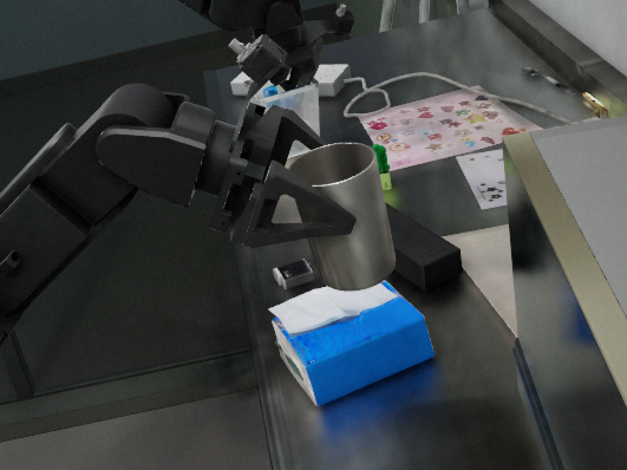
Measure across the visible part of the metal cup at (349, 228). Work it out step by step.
Real size: about 11.6 cm
Edges: (328, 145), (365, 289)
Apparent size = sqrt((365 - 328)^2 + (289 - 145)^2) = 149 px
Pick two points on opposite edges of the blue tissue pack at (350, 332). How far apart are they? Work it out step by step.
Real size: about 14.5 cm
Edges: (284, 361), (413, 306)
Apparent size = sqrt((413 - 284)^2 + (361 - 306)^2) = 140 px
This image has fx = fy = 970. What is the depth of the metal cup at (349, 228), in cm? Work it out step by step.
Depth = focal length * real size / apparent size = 970 * 11.6 / 149 = 75.5 cm
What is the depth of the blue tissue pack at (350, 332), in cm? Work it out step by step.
Depth = focal length * real size / apparent size = 970 * 14.5 / 140 = 100.5 cm
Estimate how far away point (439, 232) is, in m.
1.223
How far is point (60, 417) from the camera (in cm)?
233.2
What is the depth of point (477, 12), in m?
1.861
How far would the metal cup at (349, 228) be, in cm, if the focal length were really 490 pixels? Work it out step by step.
Depth = focal length * real size / apparent size = 490 * 11.6 / 149 = 38.1 cm
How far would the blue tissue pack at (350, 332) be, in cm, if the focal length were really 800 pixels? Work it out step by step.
Depth = focal length * real size / apparent size = 800 * 14.5 / 140 = 82.9 cm
